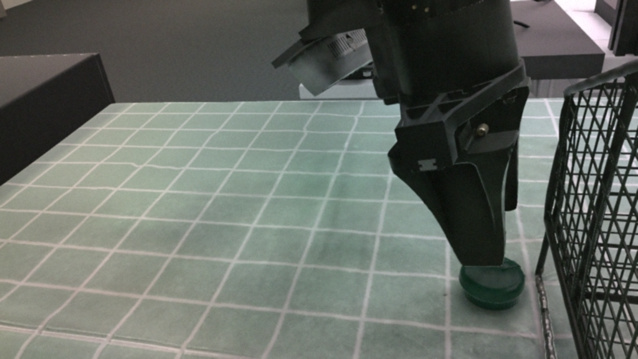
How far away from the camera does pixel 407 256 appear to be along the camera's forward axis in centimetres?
32.8

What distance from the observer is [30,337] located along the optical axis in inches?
11.56

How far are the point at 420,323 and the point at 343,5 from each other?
17.5cm

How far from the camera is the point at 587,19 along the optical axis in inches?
26.91

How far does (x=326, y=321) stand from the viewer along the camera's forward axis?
11.30 inches

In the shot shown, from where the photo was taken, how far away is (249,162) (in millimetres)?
457

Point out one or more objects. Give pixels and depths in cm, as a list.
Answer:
- black wire rack (571, 291): 22.2 cm

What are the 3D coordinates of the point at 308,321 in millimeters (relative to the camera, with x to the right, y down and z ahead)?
(-6, 82, 289)

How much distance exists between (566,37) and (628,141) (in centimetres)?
46.3

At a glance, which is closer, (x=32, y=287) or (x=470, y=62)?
(x=470, y=62)

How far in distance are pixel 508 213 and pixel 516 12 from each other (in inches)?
16.75

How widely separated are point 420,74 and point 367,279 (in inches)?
5.58

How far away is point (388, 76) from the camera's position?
247 mm

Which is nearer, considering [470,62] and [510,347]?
[470,62]

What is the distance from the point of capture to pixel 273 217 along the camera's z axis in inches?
14.99

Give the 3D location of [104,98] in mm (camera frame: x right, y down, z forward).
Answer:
(-437, -166, 1016)

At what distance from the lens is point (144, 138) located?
1.722ft
